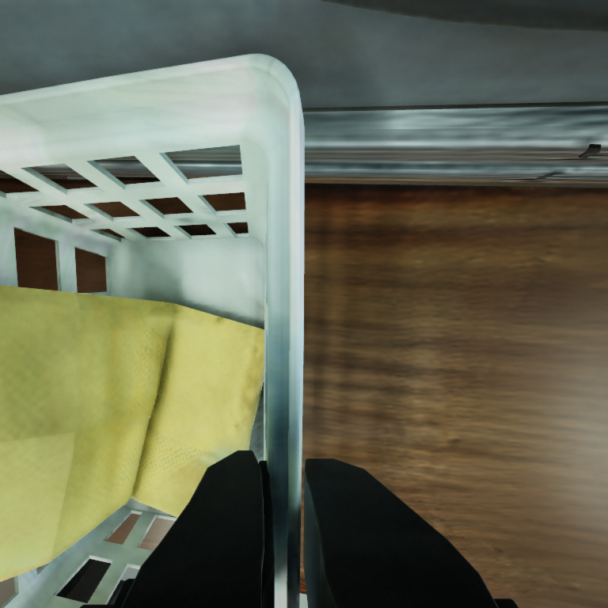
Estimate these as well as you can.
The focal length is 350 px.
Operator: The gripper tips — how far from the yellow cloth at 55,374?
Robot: Roughly 0.062 m.
